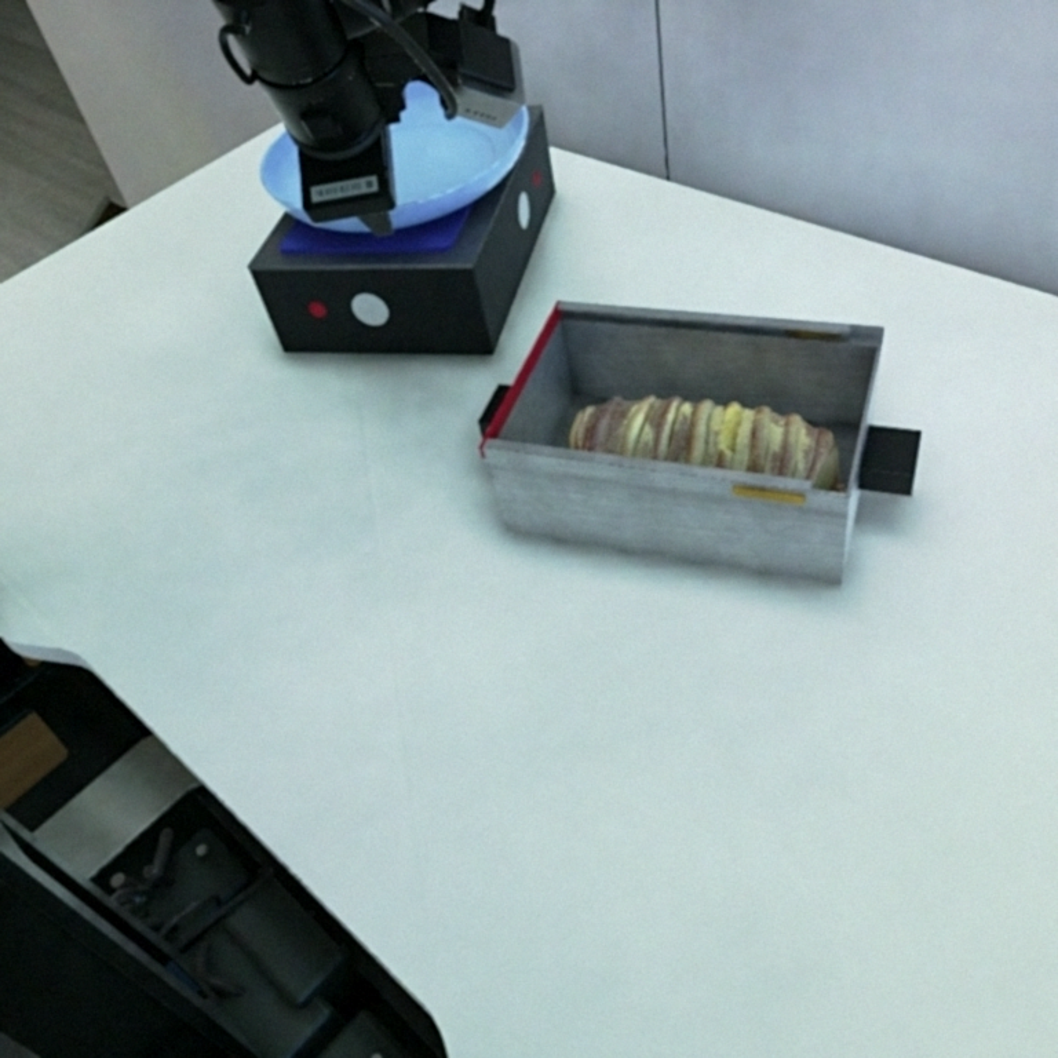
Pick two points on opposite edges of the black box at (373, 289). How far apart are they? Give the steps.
True size ≈ 23.4 cm
Opposite edges: (275, 332), (548, 214)
Size in pixels = √((548 − 275)² + (332 − 214)²) = 297 px
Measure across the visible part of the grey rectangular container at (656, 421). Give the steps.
True size ≈ 24.3 cm
Opposite edges: (491, 395), (917, 464)
Size in pixels = √((917 − 491)² + (464 − 395)²) = 432 px
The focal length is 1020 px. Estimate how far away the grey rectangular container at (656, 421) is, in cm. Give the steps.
Depth = focal length × true size / size in pixels = 1020 × 24.3 / 432 = 57.4 cm
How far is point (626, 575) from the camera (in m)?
0.56
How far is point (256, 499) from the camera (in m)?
0.66
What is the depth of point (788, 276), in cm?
72.5
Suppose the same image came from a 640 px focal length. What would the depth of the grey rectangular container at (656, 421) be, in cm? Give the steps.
Depth = focal length × true size / size in pixels = 640 × 24.3 / 432 = 36.0 cm
